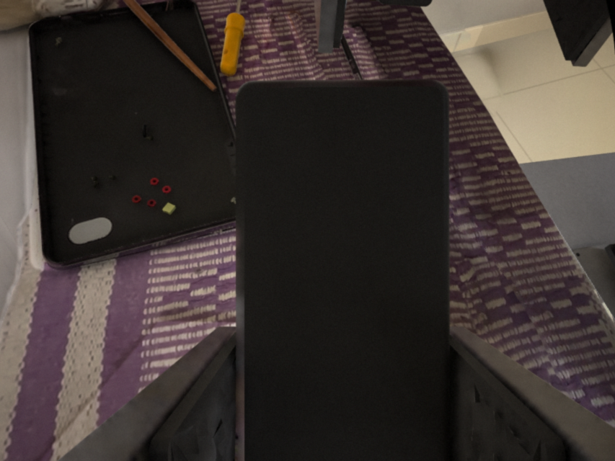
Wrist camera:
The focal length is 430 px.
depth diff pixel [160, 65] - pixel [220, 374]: 9.8 inches
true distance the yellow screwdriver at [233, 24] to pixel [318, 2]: 9.1 inches
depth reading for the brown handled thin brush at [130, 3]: 12.9 inches
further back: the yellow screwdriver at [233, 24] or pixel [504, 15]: Pixel [504, 15]
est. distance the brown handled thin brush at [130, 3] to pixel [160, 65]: 2.4 inches
